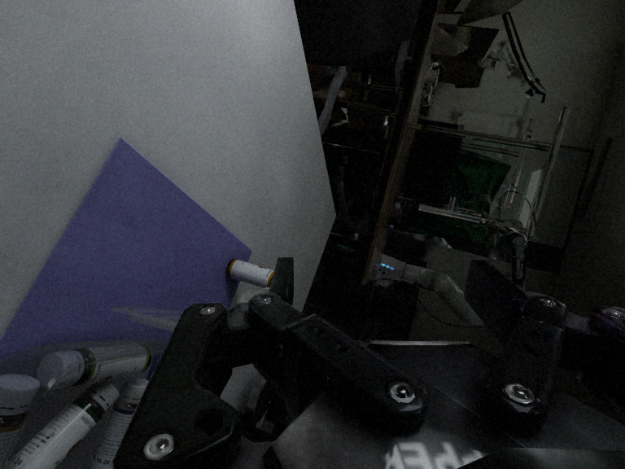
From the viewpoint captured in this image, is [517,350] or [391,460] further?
[517,350]

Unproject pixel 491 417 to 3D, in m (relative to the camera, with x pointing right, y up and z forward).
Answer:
(0.040, -0.041, 0.073)

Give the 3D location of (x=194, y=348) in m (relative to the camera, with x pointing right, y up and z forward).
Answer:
(-0.033, -0.032, 0.092)

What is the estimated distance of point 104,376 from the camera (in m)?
0.23

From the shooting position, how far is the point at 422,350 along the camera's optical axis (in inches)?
3.76

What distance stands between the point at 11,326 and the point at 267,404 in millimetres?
502

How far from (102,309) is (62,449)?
0.287ft

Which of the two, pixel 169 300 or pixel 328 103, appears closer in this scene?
pixel 169 300

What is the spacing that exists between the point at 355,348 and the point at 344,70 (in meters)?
0.97

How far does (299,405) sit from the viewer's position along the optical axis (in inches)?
3.92

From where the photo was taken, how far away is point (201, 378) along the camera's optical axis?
8.5 centimetres

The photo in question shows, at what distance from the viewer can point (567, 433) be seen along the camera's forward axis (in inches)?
2.75

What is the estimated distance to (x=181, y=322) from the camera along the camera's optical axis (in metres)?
0.10

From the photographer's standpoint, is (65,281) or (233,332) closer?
(233,332)

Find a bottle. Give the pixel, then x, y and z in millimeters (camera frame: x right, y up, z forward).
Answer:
[256,276], at (-66, -49, 388)

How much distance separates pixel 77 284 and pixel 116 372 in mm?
69

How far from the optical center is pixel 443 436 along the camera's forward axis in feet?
0.23

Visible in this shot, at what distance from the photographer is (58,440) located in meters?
0.21
